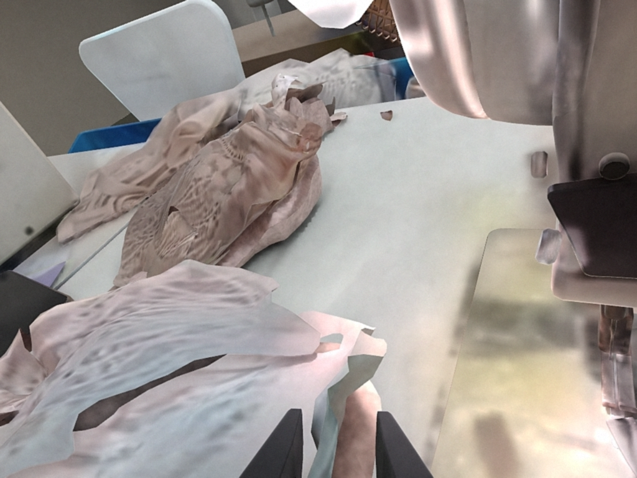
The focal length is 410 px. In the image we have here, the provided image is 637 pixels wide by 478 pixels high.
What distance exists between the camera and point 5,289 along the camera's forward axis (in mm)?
415

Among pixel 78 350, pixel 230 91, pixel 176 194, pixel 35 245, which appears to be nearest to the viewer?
pixel 78 350

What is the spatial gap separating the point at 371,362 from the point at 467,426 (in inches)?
3.64

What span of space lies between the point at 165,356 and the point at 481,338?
0.496ft

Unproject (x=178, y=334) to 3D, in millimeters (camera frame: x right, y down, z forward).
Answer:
(-56, 38, 164)

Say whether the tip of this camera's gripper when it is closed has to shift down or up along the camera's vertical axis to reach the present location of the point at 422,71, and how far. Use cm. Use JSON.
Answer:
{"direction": "up", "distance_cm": 8.2}

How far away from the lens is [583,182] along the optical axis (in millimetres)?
85

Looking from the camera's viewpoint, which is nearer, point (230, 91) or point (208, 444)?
point (208, 444)

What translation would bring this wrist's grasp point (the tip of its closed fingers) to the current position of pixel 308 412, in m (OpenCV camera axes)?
(-0.009, 0.013, 0.041)

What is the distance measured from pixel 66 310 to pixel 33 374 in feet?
0.103

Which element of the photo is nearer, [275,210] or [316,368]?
[316,368]

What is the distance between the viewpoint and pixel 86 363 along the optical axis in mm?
159

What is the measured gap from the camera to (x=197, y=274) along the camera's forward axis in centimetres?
20.4

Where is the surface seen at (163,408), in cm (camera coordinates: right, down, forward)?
(-5.8, 6.4, 15.6)

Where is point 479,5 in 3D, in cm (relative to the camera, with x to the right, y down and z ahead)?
(2.5, -3.7, 6.5)

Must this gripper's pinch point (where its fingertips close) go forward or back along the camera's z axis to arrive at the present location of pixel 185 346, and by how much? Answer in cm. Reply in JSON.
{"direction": "forward", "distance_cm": 5.5}

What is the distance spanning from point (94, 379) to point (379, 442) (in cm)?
11.3

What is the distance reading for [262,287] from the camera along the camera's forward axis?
7.69 inches

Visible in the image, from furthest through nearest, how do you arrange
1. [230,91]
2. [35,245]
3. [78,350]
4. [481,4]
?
1. [230,91]
2. [35,245]
3. [78,350]
4. [481,4]

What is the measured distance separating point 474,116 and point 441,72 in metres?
0.020

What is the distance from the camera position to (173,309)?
0.602 ft

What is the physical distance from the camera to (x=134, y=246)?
0.385 meters

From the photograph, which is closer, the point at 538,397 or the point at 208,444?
the point at 208,444

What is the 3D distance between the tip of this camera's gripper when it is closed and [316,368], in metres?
0.057

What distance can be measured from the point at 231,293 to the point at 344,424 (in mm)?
83

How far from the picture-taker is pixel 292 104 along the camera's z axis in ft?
1.282

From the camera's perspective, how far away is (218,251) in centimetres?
31.8
